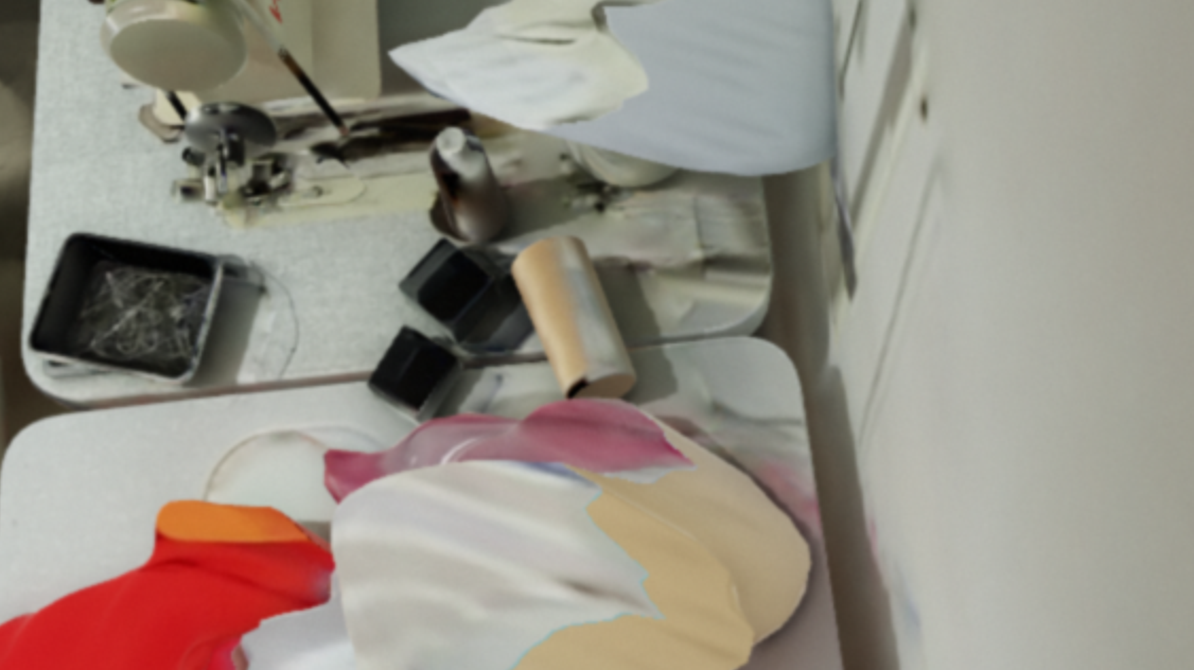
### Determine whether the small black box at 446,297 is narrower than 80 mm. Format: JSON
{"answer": true}

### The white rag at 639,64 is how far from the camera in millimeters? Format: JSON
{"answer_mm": 647}

